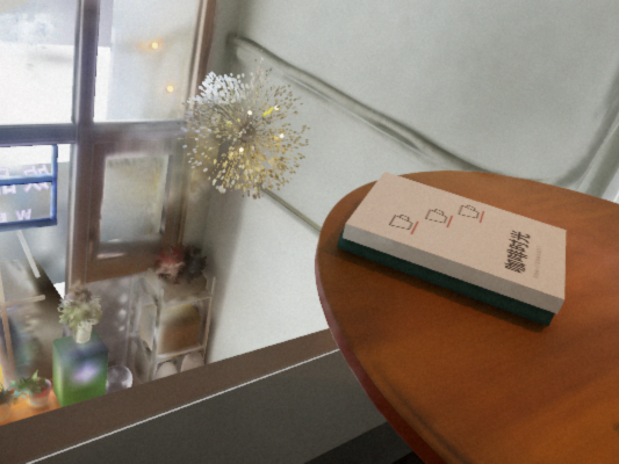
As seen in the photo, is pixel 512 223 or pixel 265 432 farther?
pixel 265 432

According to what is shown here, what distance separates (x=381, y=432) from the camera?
4.107ft

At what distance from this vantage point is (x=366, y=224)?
602 millimetres

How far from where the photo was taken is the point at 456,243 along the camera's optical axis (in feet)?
1.977

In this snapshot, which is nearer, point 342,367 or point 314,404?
point 314,404

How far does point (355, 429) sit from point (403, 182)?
0.670m

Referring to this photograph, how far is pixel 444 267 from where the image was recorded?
22.76 inches

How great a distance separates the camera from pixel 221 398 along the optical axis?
1200 millimetres

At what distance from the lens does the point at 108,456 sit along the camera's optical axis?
1028mm

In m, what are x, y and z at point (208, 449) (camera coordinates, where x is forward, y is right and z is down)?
(1.085, -0.178, 0.383)

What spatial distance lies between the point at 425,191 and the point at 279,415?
2.196ft

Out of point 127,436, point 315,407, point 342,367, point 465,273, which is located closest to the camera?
point 465,273

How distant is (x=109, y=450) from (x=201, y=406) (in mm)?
190

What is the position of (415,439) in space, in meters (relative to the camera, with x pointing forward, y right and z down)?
(0.421, 0.072, 0.141)

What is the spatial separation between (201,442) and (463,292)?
2.252 feet

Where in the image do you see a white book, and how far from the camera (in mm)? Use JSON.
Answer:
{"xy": [434, 238], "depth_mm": 603}

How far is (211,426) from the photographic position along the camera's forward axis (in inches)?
44.62

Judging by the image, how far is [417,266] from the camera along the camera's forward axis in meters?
0.595

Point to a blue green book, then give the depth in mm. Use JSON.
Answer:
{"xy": [497, 301], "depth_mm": 580}
